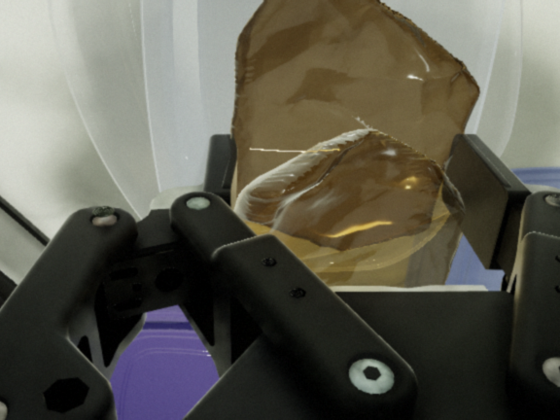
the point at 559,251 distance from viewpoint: 10 centimeters
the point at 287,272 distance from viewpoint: 9 centimeters
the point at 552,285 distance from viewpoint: 9 centimeters
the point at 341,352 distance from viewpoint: 8 centimeters
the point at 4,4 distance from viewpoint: 24 centimeters
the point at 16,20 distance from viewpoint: 24 centimeters
